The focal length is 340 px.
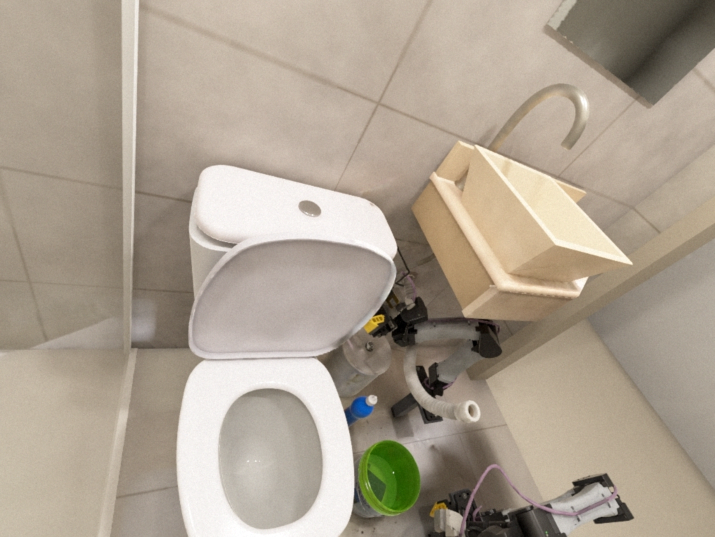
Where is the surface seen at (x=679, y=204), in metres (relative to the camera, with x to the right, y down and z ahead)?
(1.020, -0.202, 1.074)

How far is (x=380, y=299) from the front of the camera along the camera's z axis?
0.758 meters

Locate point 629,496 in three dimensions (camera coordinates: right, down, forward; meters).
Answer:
(1.340, 1.124, 1.673)

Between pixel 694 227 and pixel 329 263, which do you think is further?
pixel 694 227

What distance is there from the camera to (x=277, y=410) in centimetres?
88.4

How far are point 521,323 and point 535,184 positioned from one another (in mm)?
860

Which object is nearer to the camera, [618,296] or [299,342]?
[299,342]

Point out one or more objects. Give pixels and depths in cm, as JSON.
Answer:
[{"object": "white corrugated drain hose", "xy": [460, 411], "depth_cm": 79.5}, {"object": "toilet seat", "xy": [201, 398], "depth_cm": 71.8}, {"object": "beige sink", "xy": [489, 212], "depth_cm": 69.3}, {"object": "toilet lid", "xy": [249, 295], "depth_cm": 63.7}]

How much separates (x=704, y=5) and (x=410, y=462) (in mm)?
1324

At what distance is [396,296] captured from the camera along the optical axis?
0.841 meters

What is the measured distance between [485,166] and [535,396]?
1.623 m

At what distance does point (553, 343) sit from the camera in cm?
226.3

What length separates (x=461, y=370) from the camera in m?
1.093

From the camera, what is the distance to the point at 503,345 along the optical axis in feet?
5.102

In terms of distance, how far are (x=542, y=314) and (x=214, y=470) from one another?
2.534 ft

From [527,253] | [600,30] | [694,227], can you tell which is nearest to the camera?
[527,253]

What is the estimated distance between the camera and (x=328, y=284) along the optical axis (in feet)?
2.203

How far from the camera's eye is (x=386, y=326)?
0.889 meters
